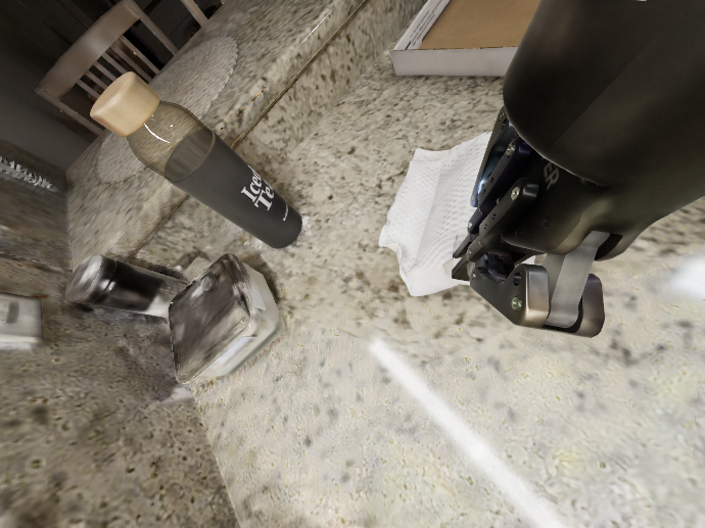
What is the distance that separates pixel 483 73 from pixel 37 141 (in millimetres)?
1111

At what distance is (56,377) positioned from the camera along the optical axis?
0.812ft

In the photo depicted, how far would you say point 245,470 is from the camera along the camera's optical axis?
27.1 cm

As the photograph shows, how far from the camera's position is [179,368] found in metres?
0.274

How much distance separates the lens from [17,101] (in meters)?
0.807

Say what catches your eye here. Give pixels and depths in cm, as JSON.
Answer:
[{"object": "chair", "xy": [58, 80], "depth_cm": 84.1}, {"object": "dark cylinder", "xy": [115, 282], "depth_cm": 32.8}, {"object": "black bottle", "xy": [222, 176], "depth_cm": 25.2}]

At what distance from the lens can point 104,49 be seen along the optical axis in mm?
886

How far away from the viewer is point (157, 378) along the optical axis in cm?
32.3

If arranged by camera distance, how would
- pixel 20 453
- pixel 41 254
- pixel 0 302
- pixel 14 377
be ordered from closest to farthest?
pixel 20 453
pixel 14 377
pixel 0 302
pixel 41 254

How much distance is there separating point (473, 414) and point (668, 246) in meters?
0.217

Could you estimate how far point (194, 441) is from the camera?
11.40 inches

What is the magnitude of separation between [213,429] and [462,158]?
1.443ft

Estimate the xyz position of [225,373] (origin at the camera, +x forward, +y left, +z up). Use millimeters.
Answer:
(302, 158, -136)

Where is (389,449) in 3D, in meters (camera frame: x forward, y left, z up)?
(0.224, -0.035, -0.173)

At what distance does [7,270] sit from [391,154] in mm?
516

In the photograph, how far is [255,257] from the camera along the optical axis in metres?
0.393

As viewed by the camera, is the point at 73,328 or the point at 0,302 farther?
the point at 73,328

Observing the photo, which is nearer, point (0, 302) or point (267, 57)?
point (0, 302)
